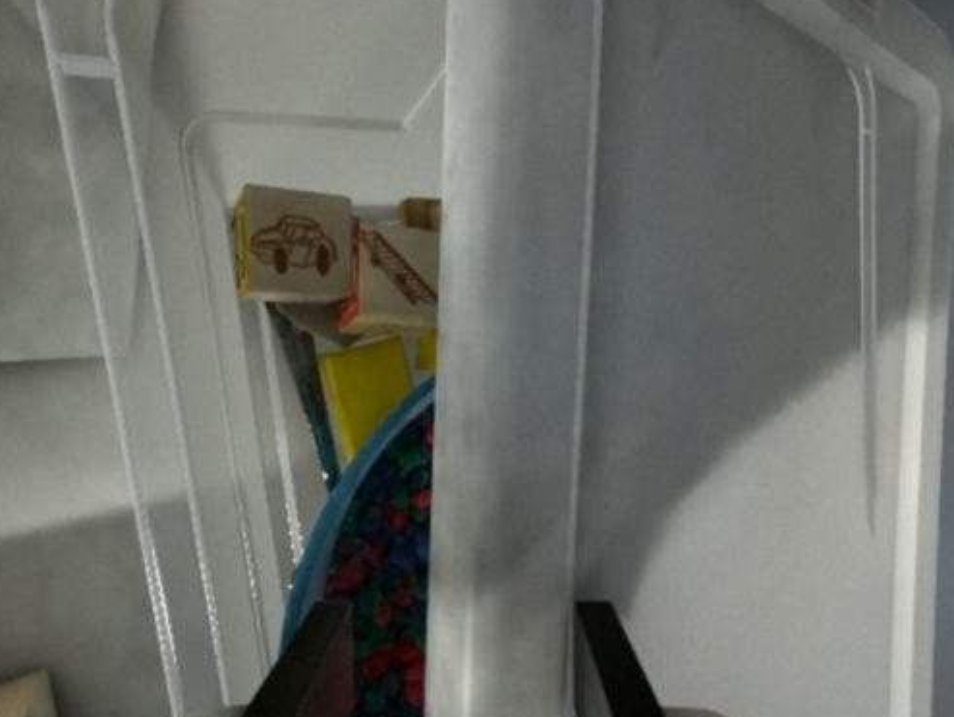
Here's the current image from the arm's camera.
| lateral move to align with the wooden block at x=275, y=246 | left by 2.2 inches |
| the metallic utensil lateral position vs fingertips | left by 2.2 inches |
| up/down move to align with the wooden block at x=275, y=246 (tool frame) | up by 3.4 inches |
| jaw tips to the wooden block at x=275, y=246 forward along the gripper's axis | 1.8 inches |
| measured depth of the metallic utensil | 7.3 inches |
